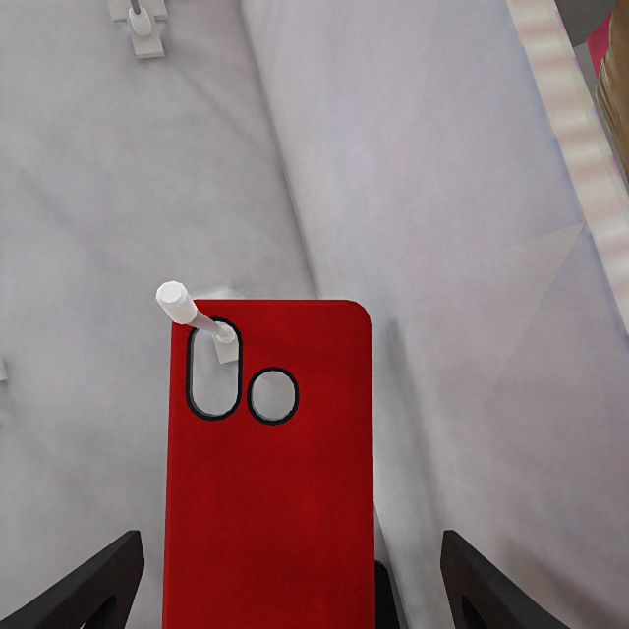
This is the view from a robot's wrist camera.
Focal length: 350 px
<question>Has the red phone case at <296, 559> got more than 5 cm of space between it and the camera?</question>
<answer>Yes</answer>
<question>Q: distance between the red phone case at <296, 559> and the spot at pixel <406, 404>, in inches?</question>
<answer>2.9 in</answer>
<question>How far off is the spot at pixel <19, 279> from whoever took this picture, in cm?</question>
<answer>21.1 cm</answer>
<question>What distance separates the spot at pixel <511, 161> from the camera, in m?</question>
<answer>0.076 m</answer>
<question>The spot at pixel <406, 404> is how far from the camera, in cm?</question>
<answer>15.7 cm</answer>
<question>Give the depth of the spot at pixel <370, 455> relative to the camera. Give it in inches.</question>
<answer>5.2 in</answer>
